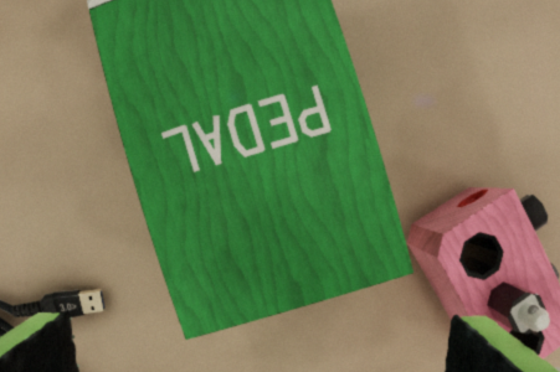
Depth-wise, along the approach, the pink pedal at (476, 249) lies in front of the fingers by 10.3 centimetres.
Along where the gripper points, the separation between its tips and the box at (219, 73) is 3.1 centimetres.
Of pixel (303, 242) and the thin black cable coil at (73, 299), the manipulator's fingertips sit nearer to pixel (303, 242).
From the hand camera's perspective, the box at (219, 73) is offset from the gripper centerline by 7.0 centimetres up.
In the photo, the box at (219, 73) is found to the left of the gripper.
Before approaching the pink pedal, the arm must first move 9.4 centimetres to the right and 0.5 centimetres up.
With the gripper as reference, pixel (374, 4) sits to the right.
The depth of pixel (334, 117) is 14.0 centimetres.
